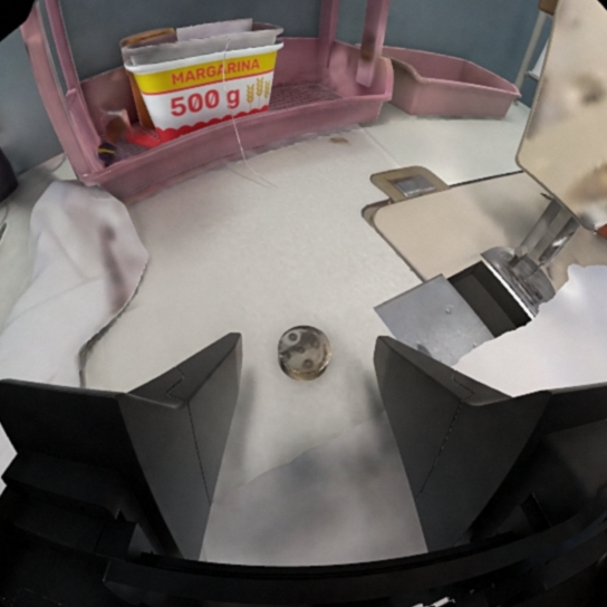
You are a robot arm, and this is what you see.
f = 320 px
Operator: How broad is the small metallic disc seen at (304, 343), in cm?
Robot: 2 centimeters
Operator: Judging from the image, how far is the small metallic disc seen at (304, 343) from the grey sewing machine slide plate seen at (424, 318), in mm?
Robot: 64 millimeters
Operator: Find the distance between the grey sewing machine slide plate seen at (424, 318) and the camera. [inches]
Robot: 6 inches
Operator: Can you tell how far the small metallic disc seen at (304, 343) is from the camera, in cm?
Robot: 13 centimeters
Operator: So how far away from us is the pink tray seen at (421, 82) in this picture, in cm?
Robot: 23 centimeters
